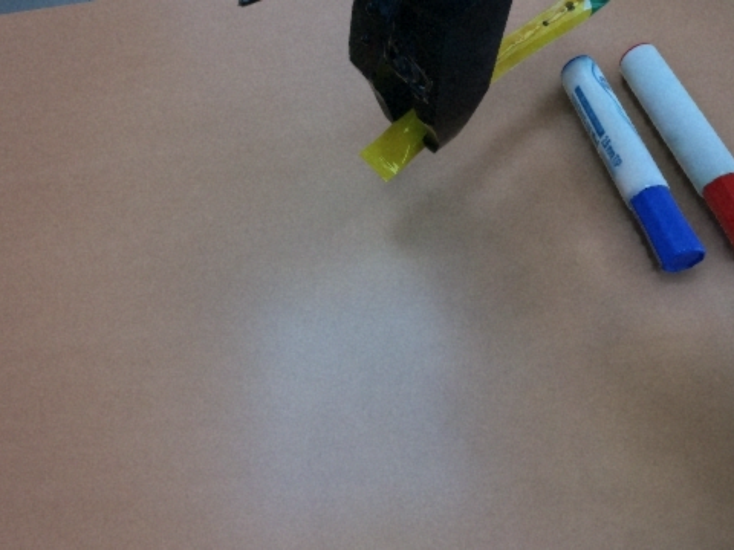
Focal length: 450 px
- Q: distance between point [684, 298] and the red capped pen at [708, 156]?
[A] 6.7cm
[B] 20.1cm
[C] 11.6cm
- A
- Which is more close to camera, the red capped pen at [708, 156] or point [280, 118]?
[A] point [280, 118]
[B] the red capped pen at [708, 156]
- B
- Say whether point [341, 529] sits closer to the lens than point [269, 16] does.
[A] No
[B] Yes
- B
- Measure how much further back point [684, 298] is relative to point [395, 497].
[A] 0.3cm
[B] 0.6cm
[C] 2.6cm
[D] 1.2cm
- C
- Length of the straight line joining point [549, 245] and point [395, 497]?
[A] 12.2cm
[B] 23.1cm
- A
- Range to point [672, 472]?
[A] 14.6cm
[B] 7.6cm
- A
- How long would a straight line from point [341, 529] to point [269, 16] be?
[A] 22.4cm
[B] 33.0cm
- B
